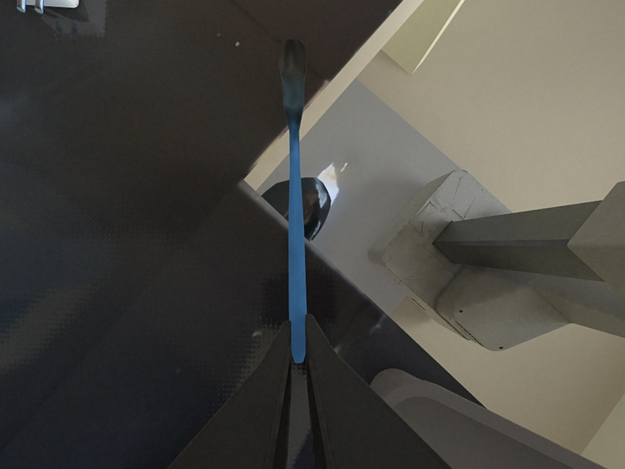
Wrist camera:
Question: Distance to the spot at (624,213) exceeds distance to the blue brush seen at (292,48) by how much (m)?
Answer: About 0.289m.

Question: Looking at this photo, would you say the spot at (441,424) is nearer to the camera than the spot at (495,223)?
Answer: Yes.

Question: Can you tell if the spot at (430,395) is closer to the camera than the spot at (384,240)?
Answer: Yes.

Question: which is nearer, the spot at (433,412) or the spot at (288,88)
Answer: The spot at (288,88).

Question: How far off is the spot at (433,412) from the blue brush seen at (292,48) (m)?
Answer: About 0.252m.

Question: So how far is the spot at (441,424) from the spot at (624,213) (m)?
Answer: About 0.502m.

